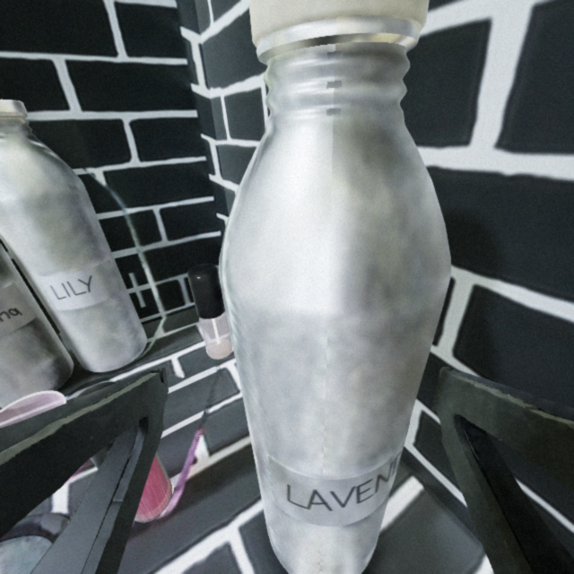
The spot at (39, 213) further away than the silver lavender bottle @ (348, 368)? Yes.
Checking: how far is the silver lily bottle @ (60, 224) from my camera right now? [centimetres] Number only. 20.1
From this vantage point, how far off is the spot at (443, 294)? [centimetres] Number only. 6.5
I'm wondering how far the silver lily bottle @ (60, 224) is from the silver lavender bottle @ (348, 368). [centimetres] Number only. 23.0
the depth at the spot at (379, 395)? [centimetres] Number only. 6.9
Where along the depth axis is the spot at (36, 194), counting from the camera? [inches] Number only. 7.4
